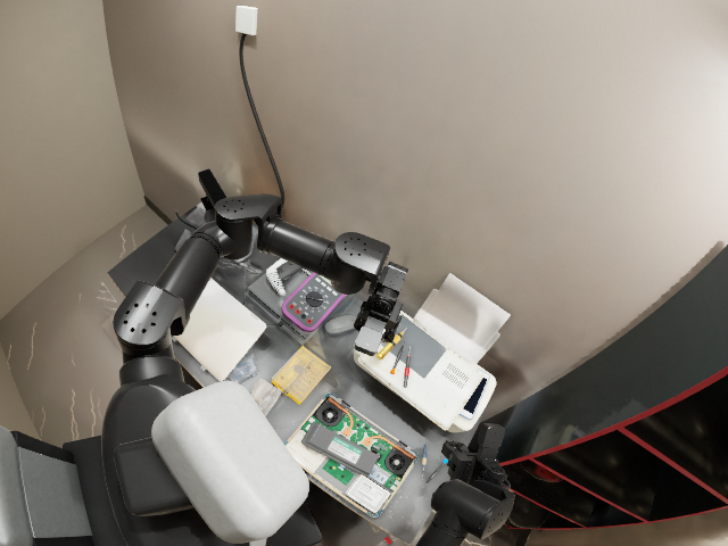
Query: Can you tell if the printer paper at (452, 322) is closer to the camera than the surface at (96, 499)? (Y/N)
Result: N
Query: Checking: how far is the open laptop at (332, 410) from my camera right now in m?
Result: Depth: 0.95 m.
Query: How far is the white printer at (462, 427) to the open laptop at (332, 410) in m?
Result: The distance is about 0.38 m.
